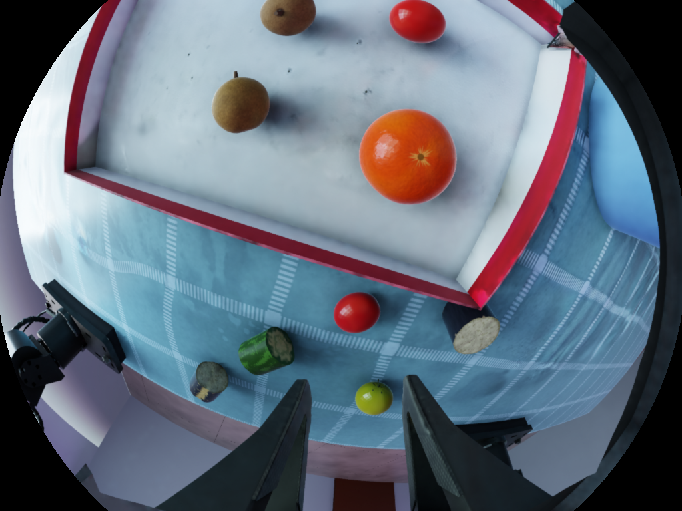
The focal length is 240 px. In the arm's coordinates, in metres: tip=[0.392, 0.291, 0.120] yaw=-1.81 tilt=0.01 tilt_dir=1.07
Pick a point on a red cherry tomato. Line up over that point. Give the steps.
Red cherry tomato: pixel (348, 314)
Spot straight below the gripper: (355, 320)
Error right in the picture ≈ -0.004 m
Error up in the picture ≈ 0.003 m
Picture right, in the arm's axes = (cos(yaw), sin(yaw)) = (cos(-1.81), sin(-1.81)) = (-0.237, -0.972)
Picture up, in the arm's axes = (-sin(yaw), cos(yaw)) = (0.972, -0.237)
Move = error right × picture right + error up × picture up = -0.004 × (-0.237, -0.972) + 0.003 × (0.972, -0.237) = (0.004, 0.003) m
New position = tip + move = (0.392, 0.291) + (0.004, 0.003) = (0.396, 0.294) m
Length of the move = √(0.004² + 0.003²) = 0.005 m
Lined up to begin with (within 0.02 m)? 0.005 < 0.02, so yes
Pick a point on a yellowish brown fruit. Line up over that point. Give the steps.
Yellowish brown fruit: pixel (243, 94)
Spot straight below the gripper: (355, 320)
Error right in the picture ≈ -0.044 m
Error up in the picture ≈ 0.119 m
Picture right, in the arm's axes = (cos(yaw), sin(yaw)) = (cos(-1.81), sin(-1.81)) = (-0.237, -0.972)
Picture up, in the arm's axes = (-sin(yaw), cos(yaw)) = (0.972, -0.237)
Move = error right × picture right + error up × picture up = -0.044 × (-0.237, -0.972) + 0.119 × (0.972, -0.237) = (0.126, 0.015) m
New position = tip + move = (0.392, 0.291) + (0.126, 0.015) = (0.518, 0.306) m
Length of the move = √(0.126² + 0.015²) = 0.127 m
Lined up to begin with (within 0.02 m)? 0.127 ≥ 0.02, so no
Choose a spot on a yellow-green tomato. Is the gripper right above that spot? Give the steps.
Yellow-green tomato: pixel (369, 404)
Spot straight below the gripper: (355, 320)
Error right in the picture ≈ 0.011 m
Error up in the picture ≈ -0.091 m
Picture right, in the arm's axes = (cos(yaw), sin(yaw)) = (cos(-1.81), sin(-1.81)) = (-0.237, -0.972)
Picture up, in the arm's axes = (-sin(yaw), cos(yaw)) = (0.972, -0.237)
Move = error right × picture right + error up × picture up = 0.011 × (-0.237, -0.972) + (-0.091) × (0.972, -0.237) = (-0.091, 0.011) m
New position = tip + move = (0.392, 0.291) + (-0.091, 0.011) = (0.301, 0.302) m
Length of the move = √((-0.091)² + 0.011²) = 0.092 m
Lined up (within 0.02 m)? 0.092 ≥ 0.02, so no
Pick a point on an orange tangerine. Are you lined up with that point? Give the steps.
Orange tangerine: pixel (416, 146)
Spot straight below the gripper: (355, 320)
Error right in the picture ≈ 0.024 m
Error up in the picture ≈ 0.091 m
Picture right, in the arm's axes = (cos(yaw), sin(yaw)) = (cos(-1.81), sin(-1.81)) = (-0.237, -0.972)
Picture up, in the arm's axes = (-sin(yaw), cos(yaw)) = (0.972, -0.237)
Move = error right × picture right + error up × picture up = 0.024 × (-0.237, -0.972) + 0.091 × (0.972, -0.237) = (0.083, -0.045) m
New position = tip + move = (0.392, 0.291) + (0.083, -0.045) = (0.475, 0.246) m
Length of the move = √(0.083² + (-0.045)²) = 0.094 m
Lined up (within 0.02 m)? 0.094 ≥ 0.02, so no
